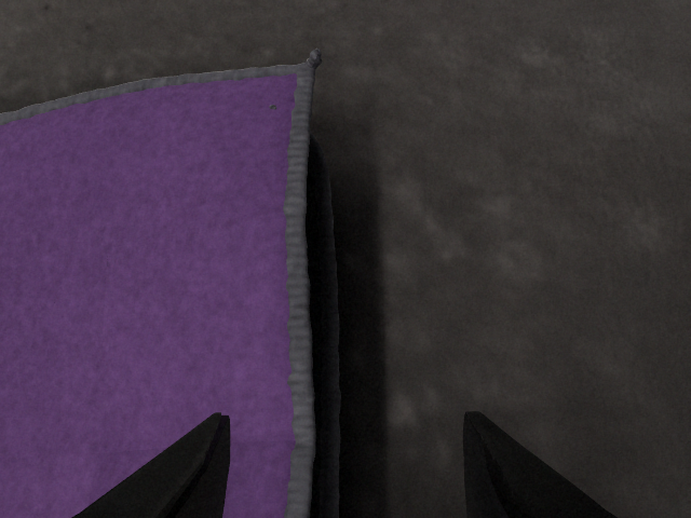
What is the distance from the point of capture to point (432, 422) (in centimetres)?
20.1

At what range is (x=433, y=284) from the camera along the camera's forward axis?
0.217 metres

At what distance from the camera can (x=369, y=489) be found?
0.194 meters

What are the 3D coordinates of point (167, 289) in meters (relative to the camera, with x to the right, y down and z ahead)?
(-0.047, 0.008, 0.180)

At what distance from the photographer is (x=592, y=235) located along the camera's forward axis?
22.4cm

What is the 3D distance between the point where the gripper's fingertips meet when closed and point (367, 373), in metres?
0.084

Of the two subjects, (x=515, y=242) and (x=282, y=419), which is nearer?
(x=282, y=419)

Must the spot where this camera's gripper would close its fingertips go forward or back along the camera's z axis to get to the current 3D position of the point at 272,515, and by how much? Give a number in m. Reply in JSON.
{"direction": "forward", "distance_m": 0.031}

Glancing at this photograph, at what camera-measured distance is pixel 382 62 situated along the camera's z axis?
0.818ft

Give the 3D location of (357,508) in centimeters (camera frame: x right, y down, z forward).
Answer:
(0.3, 7.0, 19.3)

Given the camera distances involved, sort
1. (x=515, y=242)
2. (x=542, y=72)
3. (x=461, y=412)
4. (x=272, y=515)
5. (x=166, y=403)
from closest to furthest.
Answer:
1. (x=272, y=515)
2. (x=166, y=403)
3. (x=461, y=412)
4. (x=515, y=242)
5. (x=542, y=72)

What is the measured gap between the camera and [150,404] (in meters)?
0.177

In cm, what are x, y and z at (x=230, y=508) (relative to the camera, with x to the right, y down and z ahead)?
(-2.6, 5.7, 15.7)

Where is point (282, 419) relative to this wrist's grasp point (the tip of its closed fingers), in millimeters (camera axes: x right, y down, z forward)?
(-14, 5, 41)

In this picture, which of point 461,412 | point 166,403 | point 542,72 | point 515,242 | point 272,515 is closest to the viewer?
point 272,515

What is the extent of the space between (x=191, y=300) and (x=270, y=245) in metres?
0.025

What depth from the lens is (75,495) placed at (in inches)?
6.94

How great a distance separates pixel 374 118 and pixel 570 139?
0.068 metres

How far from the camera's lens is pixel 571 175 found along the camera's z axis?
23.2cm

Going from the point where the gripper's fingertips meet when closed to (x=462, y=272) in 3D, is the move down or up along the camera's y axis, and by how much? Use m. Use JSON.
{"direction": "up", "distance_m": 0.029}

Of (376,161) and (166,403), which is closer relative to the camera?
(166,403)

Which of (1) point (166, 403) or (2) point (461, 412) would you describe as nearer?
(1) point (166, 403)

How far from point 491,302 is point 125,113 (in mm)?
126

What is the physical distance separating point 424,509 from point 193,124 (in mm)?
127

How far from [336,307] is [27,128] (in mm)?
114

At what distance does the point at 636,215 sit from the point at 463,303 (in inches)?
2.61

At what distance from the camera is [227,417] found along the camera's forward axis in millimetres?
120
